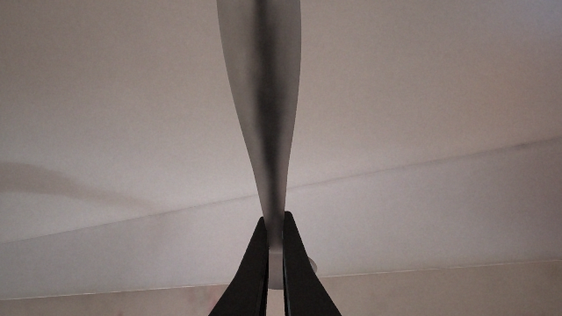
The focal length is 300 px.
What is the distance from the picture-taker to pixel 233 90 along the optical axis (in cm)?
7.1

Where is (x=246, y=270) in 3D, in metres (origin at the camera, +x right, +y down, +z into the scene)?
(-0.010, 0.034, 0.089)

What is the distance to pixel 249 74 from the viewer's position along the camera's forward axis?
0.067m

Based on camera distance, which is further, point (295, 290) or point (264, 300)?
point (264, 300)

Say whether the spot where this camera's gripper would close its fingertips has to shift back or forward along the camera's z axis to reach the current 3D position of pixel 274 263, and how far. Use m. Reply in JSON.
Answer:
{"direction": "forward", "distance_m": 0.041}

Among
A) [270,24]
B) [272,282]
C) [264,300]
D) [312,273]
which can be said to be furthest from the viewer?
[272,282]

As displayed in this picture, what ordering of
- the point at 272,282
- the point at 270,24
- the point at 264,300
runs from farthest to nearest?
the point at 272,282, the point at 264,300, the point at 270,24

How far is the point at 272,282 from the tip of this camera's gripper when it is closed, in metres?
0.069

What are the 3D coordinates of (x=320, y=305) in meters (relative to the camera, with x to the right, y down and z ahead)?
(0.010, 0.037, 0.074)

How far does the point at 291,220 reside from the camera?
0.109 m

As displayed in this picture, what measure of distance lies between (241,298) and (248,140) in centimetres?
4.2

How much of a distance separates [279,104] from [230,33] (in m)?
0.019

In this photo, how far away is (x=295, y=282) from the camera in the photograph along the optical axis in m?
0.081

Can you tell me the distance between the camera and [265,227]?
0.110m

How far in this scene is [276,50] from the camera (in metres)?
0.063

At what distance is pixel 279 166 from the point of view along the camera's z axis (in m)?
0.086

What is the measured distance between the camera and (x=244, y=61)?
6.5 cm

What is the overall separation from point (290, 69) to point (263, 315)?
0.086 m

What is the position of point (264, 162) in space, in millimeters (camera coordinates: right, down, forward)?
(-5, 1, 84)

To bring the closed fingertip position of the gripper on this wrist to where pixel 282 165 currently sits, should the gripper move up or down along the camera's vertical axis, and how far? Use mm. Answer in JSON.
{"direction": "up", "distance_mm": 24}

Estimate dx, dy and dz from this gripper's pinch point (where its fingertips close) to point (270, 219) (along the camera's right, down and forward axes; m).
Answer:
(-0.002, -0.006, -0.020)

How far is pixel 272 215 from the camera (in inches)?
3.96

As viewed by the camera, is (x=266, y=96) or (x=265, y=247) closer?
(x=266, y=96)
